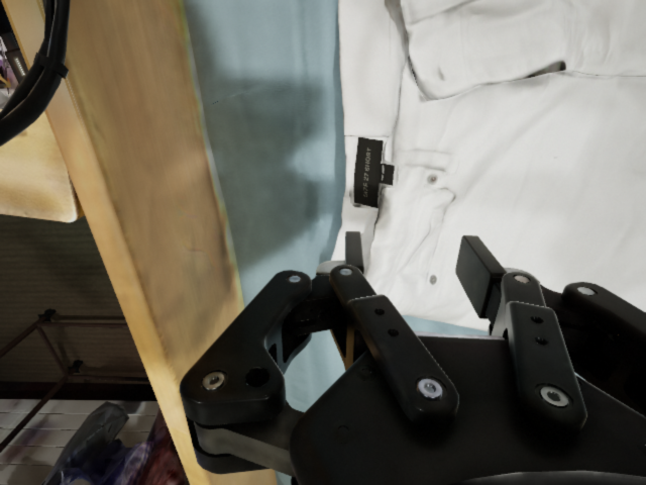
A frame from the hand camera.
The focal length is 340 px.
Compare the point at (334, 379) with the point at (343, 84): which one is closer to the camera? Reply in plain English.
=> Of the point at (343, 84) and the point at (334, 379), the one nearer the lens is the point at (343, 84).
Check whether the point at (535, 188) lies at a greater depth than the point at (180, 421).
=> Yes
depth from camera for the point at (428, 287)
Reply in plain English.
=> The distance between the lens and the point at (428, 287) is 33.8 cm.
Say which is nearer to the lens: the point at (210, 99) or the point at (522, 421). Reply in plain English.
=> Of the point at (522, 421) and the point at (210, 99), the one nearer the lens is the point at (522, 421).
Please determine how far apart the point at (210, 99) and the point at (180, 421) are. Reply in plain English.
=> distance from the point at (210, 99) to the point at (180, 421) is roughly 24.9 cm
